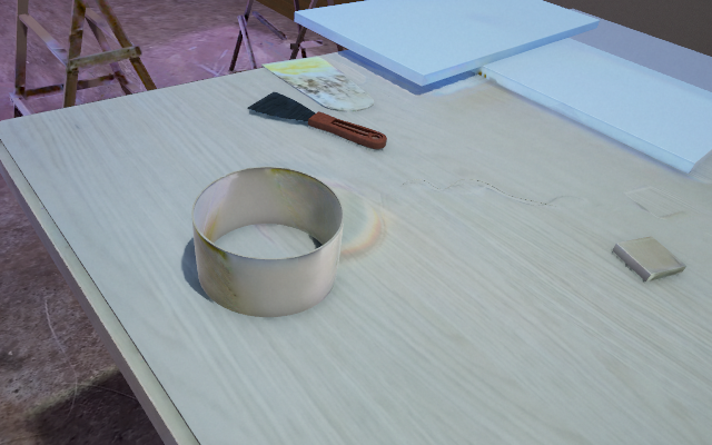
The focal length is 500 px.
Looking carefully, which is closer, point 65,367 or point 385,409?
point 385,409

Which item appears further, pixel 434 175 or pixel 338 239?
pixel 434 175

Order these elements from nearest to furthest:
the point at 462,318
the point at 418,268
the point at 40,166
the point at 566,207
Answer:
the point at 462,318, the point at 418,268, the point at 40,166, the point at 566,207

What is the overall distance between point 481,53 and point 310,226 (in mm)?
496

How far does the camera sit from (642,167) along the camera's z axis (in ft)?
2.090

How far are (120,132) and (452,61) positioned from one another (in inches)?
18.57

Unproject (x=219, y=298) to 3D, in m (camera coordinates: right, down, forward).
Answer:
(-0.102, 0.057, 0.373)

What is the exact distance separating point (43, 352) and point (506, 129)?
1.504 m

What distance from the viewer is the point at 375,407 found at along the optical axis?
0.330 meters

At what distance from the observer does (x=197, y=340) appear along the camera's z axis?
35.2cm

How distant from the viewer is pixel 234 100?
2.090 ft

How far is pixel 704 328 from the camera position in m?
0.427

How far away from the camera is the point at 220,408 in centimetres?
31.5

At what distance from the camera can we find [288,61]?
748 millimetres

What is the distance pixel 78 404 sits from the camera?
1388 millimetres

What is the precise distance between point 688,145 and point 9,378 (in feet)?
5.617

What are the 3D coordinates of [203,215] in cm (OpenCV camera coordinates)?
(-12.2, -0.6, 39.6)
